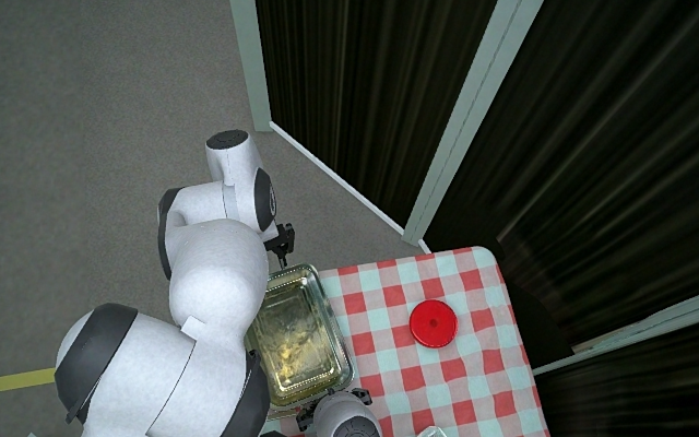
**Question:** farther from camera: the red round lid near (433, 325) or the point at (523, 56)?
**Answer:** the red round lid near (433, 325)

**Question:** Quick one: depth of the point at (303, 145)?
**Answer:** 2046 mm

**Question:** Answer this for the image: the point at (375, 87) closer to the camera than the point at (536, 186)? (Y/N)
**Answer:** N

